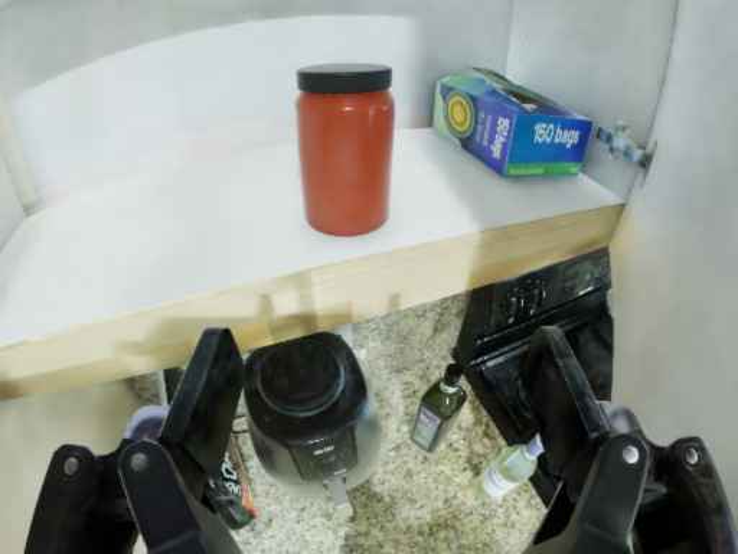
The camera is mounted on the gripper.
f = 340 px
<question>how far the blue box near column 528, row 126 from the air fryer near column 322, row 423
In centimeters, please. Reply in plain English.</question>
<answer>Taking depth into account, the blue box near column 528, row 126 and the air fryer near column 322, row 423 are 48.4 cm apart.</answer>
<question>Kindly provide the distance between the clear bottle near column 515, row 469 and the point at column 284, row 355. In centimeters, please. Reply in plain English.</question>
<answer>In the real scene, the clear bottle near column 515, row 469 and the point at column 284, row 355 are separated by 45.7 cm, point to point.</answer>
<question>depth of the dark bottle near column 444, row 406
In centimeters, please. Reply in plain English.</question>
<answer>By my estimate, the dark bottle near column 444, row 406 is 59.8 cm from the camera.</answer>
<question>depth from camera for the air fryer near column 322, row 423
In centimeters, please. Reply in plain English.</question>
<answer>Measured from the camera, the air fryer near column 322, row 423 is 48.7 cm away.</answer>
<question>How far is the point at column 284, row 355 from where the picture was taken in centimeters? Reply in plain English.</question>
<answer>The range from the camera to the point at column 284, row 355 is 56.3 cm.</answer>
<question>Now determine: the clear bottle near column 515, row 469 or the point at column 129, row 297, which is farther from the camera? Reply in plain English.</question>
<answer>For the clear bottle near column 515, row 469 versus the point at column 129, row 297, the deeper object is the clear bottle near column 515, row 469.</answer>
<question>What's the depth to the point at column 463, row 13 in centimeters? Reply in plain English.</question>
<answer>The image puts the point at column 463, row 13 at a depth of 38.3 cm.</answer>
